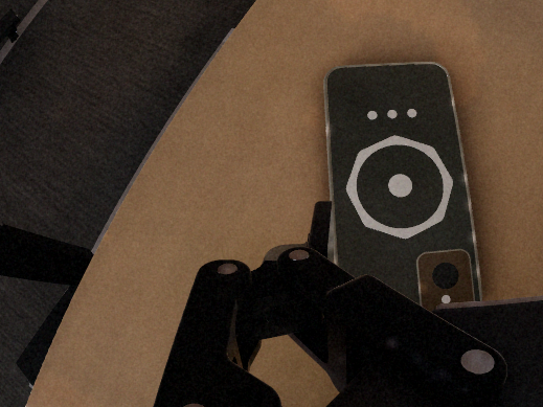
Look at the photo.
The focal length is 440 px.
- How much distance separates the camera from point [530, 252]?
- ~20.8 cm
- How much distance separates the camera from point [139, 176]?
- ~25.6 cm
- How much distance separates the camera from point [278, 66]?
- ~25.8 cm
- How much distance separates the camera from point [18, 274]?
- ~72.3 cm
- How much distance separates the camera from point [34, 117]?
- ~117.6 cm
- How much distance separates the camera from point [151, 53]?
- ~115.2 cm
